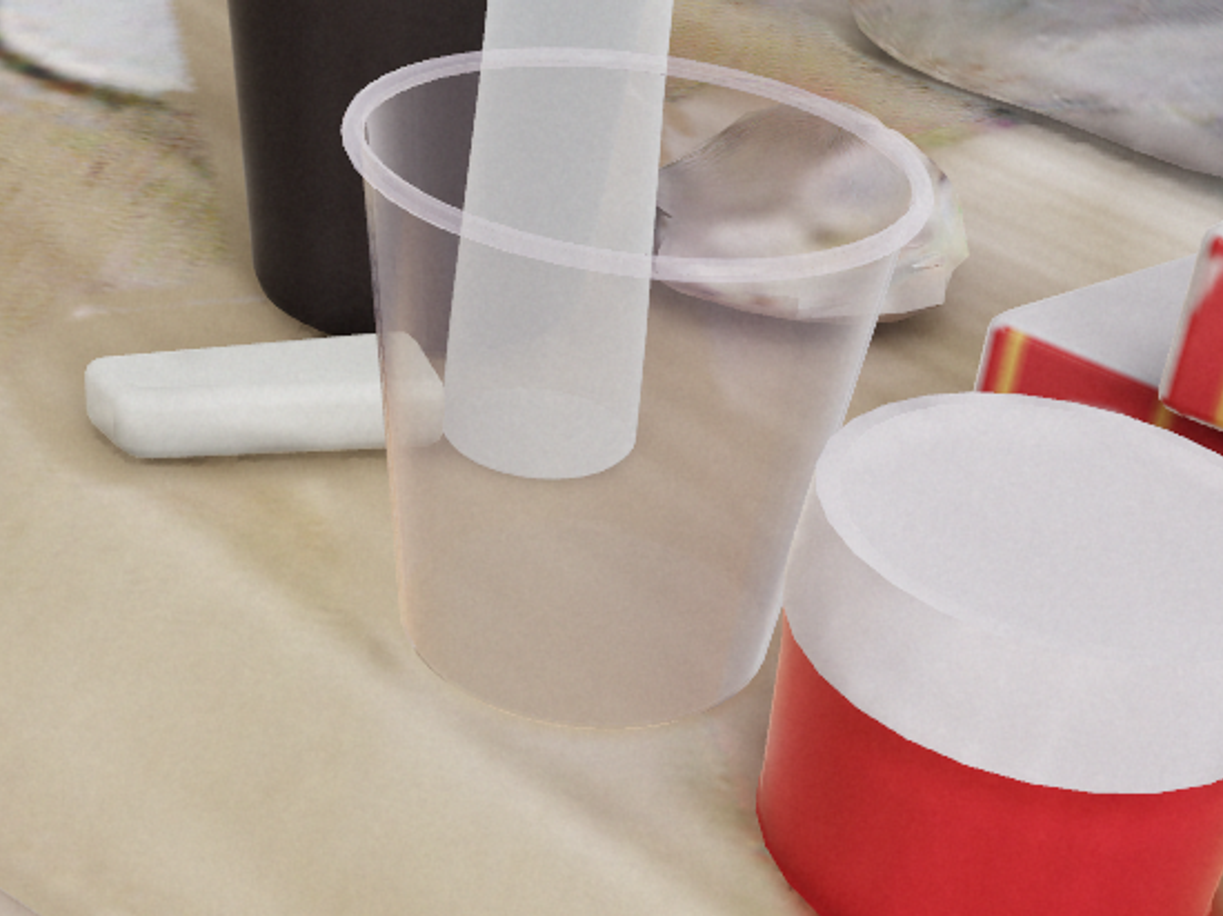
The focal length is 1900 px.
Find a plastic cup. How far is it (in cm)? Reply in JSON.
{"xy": [608, 281], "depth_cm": 21.8}
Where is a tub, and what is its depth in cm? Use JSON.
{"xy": [988, 830], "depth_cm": 21.7}
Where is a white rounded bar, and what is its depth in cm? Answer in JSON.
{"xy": [203, 385], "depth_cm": 30.6}
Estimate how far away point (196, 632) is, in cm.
27.2
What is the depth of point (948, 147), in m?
0.494
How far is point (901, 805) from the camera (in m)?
0.221
